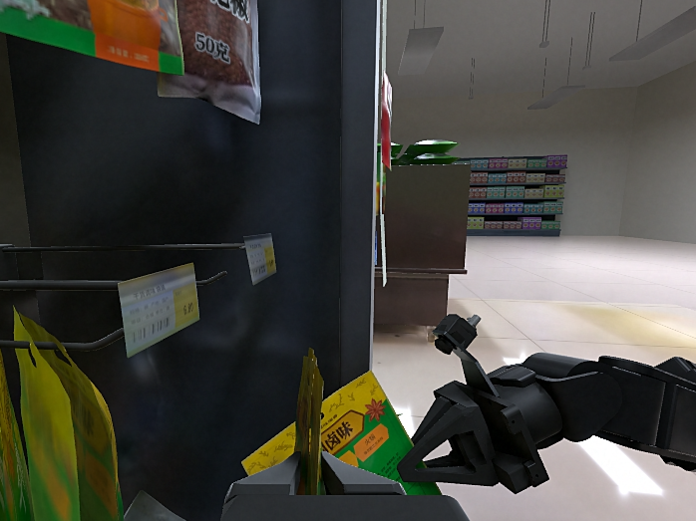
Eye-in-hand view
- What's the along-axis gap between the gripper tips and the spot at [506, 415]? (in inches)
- Estimated 4 in.
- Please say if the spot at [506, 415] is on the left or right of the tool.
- Right, I think.
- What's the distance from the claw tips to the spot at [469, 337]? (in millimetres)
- Estimated at 212 mm.
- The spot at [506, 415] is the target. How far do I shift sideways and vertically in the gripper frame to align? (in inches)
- You'd move 6 in to the right and 1 in down.
